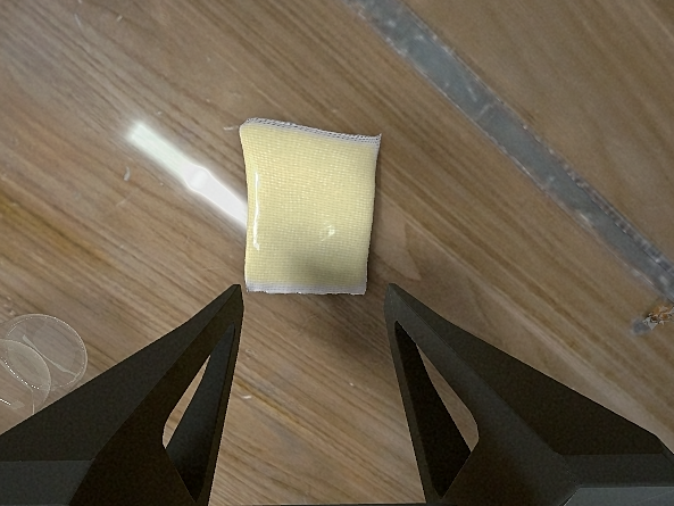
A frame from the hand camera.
fingers to the spot at (151, 22) how far
In centimeters, please.
=> 17.4
Say the move that gets the fingers lined up with the yellow sponge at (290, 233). In centimeters, please. Positive means right and down.
=> [-1.2, +0.0]
How far should the end effector advance along its axis to be level with the yellow sponge? In centimeters, please.
=> 4.9
Where does the spot at (556, 309) lie vertically with respect to the gripper's line of approach, according to the wrist camera? In centimeters, please. Use signs: + is down.
=> +6.1
Looking at this frame, how far are the fingertips from the spot at (526, 47)? In centimeters, please.
=> 18.6
